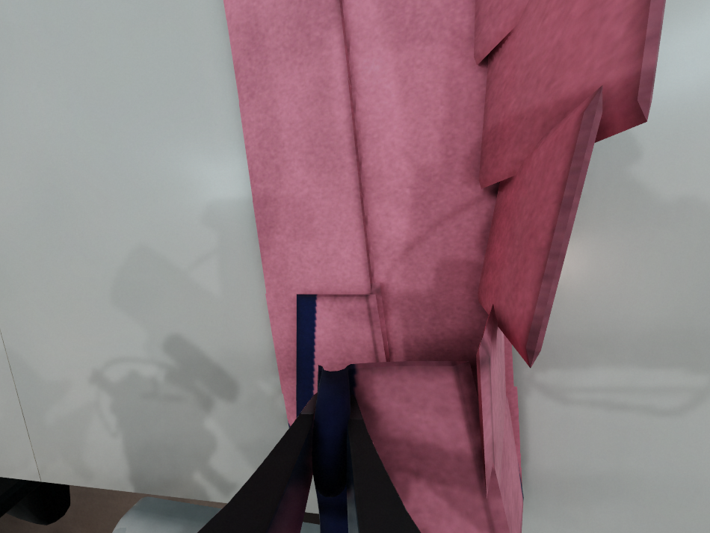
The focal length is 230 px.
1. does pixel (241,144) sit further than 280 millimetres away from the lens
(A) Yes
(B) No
B
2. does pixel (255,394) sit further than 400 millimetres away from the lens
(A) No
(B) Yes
A
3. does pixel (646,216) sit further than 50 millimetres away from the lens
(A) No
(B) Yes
B
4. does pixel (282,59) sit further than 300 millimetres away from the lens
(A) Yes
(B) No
B
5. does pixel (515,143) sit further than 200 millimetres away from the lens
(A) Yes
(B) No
B
